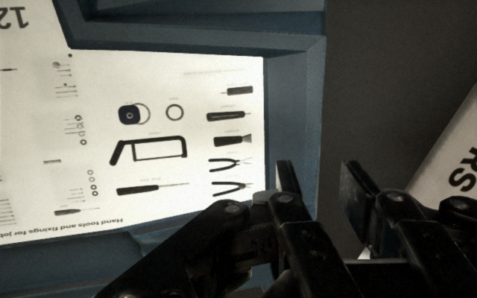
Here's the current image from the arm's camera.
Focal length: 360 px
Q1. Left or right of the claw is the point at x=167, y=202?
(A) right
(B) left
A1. (B) left

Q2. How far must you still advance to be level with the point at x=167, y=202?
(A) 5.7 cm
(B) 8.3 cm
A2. (A) 5.7 cm

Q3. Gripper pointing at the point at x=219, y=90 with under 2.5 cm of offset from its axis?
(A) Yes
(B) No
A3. (B) No

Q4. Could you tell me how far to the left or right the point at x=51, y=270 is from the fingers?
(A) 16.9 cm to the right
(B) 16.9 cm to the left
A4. (B) 16.9 cm to the left

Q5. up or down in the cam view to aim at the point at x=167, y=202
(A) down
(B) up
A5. (A) down

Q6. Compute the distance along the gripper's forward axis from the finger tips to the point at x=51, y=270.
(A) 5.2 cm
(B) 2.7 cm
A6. (A) 5.2 cm

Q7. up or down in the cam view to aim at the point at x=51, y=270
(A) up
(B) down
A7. (B) down

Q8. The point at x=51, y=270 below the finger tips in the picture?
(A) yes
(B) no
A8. (A) yes

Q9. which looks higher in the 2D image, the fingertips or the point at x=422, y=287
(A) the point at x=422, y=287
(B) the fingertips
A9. (B) the fingertips

